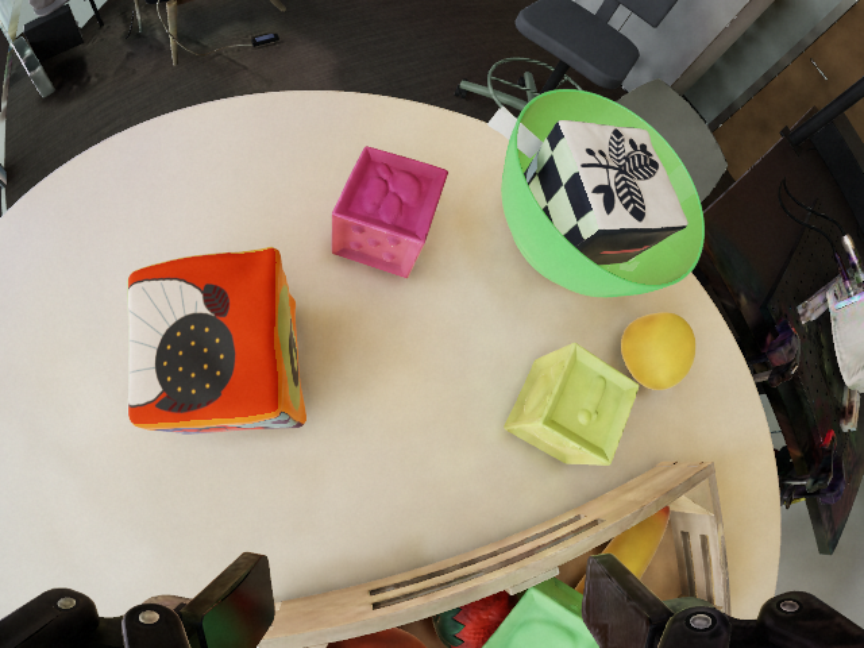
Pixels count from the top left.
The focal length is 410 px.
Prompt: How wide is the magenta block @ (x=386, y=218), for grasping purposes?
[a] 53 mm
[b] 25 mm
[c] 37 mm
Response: a

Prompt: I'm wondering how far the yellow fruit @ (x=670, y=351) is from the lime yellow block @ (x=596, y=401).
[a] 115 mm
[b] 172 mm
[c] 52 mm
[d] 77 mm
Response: d

